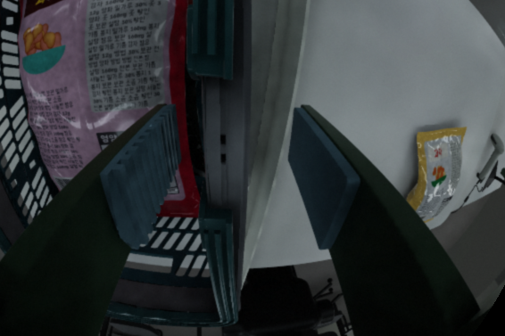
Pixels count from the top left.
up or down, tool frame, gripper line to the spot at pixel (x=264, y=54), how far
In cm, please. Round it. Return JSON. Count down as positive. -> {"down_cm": -2}
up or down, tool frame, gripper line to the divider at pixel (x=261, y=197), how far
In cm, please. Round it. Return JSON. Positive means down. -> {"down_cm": 14}
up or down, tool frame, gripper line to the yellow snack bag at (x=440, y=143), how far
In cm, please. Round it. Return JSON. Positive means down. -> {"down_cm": 8}
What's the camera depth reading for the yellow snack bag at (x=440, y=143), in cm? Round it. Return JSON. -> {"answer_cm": 24}
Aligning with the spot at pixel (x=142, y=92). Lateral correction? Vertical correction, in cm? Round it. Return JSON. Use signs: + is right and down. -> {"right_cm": -6, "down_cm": -1}
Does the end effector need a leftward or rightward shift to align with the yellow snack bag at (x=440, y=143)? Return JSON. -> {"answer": "right"}
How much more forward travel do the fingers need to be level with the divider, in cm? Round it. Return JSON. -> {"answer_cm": 12}
